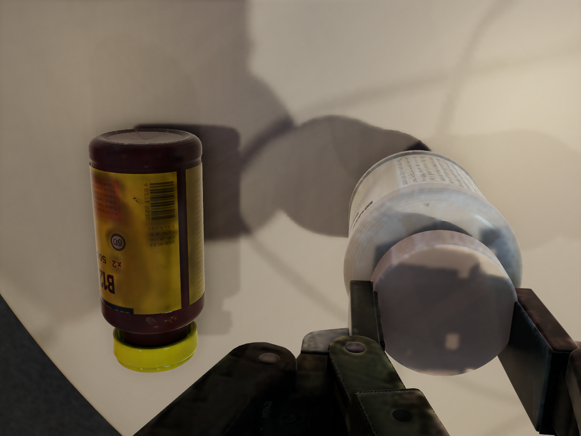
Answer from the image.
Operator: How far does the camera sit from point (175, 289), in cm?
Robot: That's 25.3 cm.
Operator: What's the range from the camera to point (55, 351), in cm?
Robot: That's 32.0 cm.
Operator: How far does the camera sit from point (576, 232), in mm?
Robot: About 270 mm from the camera.
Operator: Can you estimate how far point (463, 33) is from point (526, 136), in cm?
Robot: Estimated: 5.5 cm.
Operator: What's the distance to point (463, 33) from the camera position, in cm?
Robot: Depth: 24.9 cm.
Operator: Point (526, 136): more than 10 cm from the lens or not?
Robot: Yes
